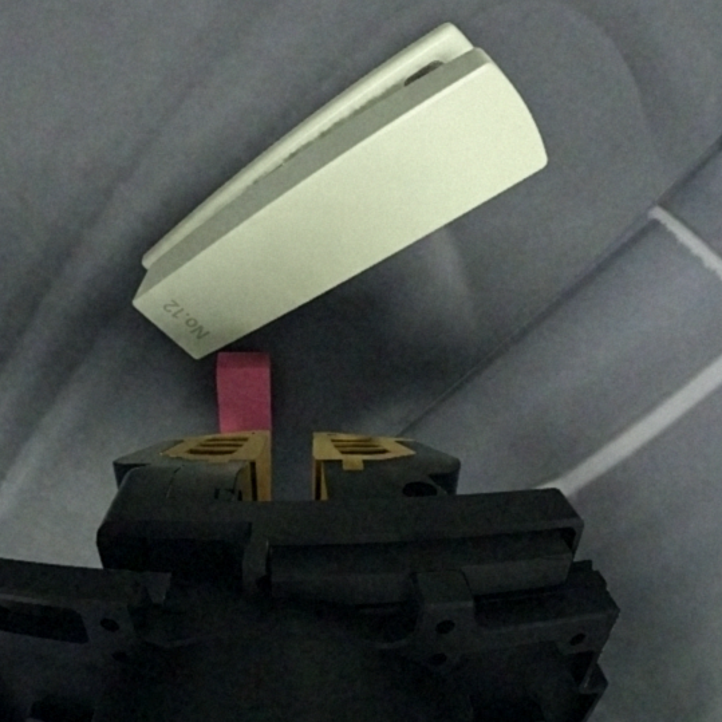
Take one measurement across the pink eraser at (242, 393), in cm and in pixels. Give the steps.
Physical span ≈ 1.9 cm
Endpoints: (218, 393), (270, 393)
Span in pixels = 270 − 218 = 52 px
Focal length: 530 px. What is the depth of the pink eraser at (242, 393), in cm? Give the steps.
Distance from the camera = focal length × physical span / span in pixels = 530 × 1.9 / 52 = 19.4 cm
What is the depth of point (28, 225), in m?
0.16
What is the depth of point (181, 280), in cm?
13.3
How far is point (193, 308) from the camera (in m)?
0.14
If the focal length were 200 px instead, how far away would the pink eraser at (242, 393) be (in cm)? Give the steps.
Distance from the camera = focal length × physical span / span in pixels = 200 × 1.9 / 52 = 7.3 cm
